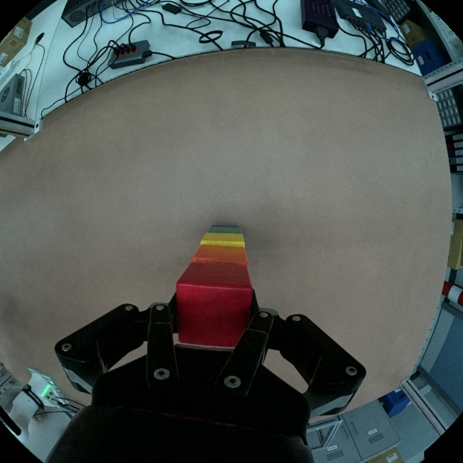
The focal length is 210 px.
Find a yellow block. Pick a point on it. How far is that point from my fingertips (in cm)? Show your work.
Where the fingertips would meet: pixel (216, 297), depth: about 16.0 cm
Yellow block: pixel (224, 238), depth: about 24.6 cm
Ahead = object depth - fingertip depth = 24.6 - 16.0 = 8.6 cm
Right of the fingertips: about 0.4 cm
Down from the fingertips: about -4.5 cm
Straight-line distance = sqrt(ahead^2 + right^2 + down^2) = sqrt(8.6^2 + 0.4^2 + (-4.5)^2) = 9.7 cm
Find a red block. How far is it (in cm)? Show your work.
Position in the image: (218, 323)
Edges: (176, 302), (249, 307)
Apparent size = sqrt((249 - 176)^2 + (307 - 302)^2) = 73 px
Real size: about 4.7 cm
Distance = focal length * real size / apparent size = 210 * 4.7 / 73 = 13.5 cm
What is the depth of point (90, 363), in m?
0.06
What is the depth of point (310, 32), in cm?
30.7
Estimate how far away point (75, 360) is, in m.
0.06
